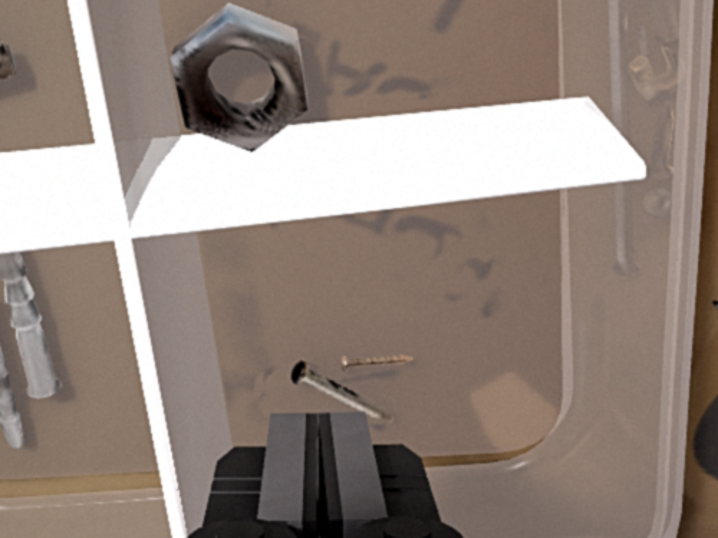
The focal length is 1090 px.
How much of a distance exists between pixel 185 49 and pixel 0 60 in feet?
0.13

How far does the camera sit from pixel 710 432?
0.930ft

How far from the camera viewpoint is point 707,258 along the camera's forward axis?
26.2 centimetres

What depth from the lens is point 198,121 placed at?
22.2cm

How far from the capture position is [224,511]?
13.2 centimetres

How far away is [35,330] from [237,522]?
14.9cm

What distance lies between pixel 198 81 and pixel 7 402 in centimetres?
9.6

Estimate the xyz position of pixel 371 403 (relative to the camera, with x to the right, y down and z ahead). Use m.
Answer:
(0.003, 0.033, 0.266)

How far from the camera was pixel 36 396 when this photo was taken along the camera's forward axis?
0.835ft

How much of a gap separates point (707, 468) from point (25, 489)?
0.18m

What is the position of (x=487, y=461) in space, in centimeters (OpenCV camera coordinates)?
(3.3, 4.9, 28.3)

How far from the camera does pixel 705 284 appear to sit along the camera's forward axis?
0.27 m

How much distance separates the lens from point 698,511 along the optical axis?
294 mm

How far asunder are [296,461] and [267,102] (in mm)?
106

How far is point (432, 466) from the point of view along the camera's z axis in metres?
0.28

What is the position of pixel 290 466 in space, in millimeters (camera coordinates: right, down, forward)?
(-8, 25, 135)

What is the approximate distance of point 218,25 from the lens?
21.4 cm
